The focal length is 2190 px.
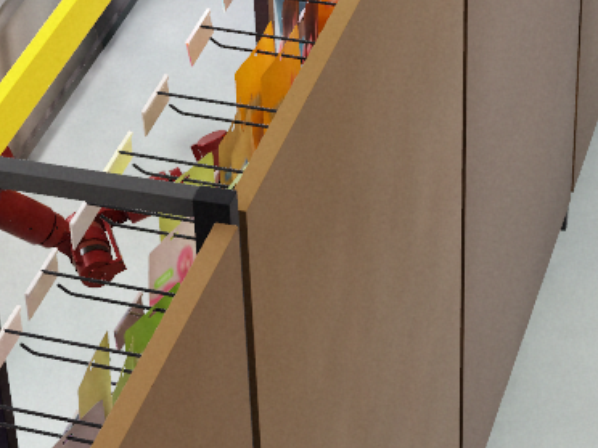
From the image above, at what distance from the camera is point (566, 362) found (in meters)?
5.087

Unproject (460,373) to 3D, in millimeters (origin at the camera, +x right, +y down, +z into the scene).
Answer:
(318, 295, 4316)

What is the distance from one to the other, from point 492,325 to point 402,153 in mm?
1159

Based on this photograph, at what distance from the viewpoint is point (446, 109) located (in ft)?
12.352

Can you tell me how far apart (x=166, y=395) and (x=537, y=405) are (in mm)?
2601

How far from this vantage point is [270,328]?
2.863 m

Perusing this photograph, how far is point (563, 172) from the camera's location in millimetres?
5238

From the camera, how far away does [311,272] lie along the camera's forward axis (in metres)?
3.025

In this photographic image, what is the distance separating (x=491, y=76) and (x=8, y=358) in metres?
1.591

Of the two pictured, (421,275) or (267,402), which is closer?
(267,402)

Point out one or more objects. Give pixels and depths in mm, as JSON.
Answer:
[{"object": "snack rack", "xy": [436, 206], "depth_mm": 3807}]

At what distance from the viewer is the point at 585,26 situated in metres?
5.244

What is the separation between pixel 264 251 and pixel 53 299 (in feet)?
8.628

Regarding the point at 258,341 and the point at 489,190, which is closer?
the point at 258,341

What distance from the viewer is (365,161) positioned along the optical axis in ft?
10.640

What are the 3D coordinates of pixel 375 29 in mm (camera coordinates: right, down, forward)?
(111, -283, 3180)

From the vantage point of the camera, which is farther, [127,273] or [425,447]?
[127,273]

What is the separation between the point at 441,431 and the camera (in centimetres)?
417.1
